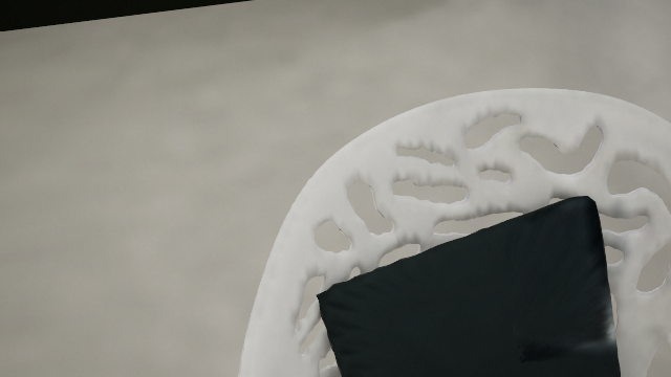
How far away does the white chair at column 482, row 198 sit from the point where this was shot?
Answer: Maybe 1.125 m.
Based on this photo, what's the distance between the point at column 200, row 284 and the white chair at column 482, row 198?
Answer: Estimated: 1.200 m.
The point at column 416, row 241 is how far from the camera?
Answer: Roughly 1.115 m.
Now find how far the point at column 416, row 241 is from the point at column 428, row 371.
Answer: It's about 0.127 m.
